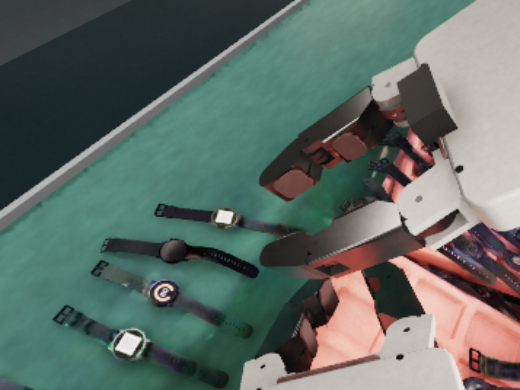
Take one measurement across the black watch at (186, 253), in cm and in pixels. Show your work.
Actual size ≈ 23.4 cm
Edge pixels: (105, 240), (254, 265)
Size in pixels = √((254 − 105)² + (265 − 240)²) = 151 px
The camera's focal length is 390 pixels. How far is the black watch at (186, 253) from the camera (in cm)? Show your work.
Depth = focal length × actual size / size in pixels = 390 × 23.4 / 151 = 60.4 cm
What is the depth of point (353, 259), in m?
0.272
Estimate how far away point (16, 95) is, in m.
0.721
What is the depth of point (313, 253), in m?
0.277
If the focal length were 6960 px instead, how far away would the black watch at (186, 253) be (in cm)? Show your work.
Depth = focal length × actual size / size in pixels = 6960 × 23.4 / 151 = 1078.6 cm
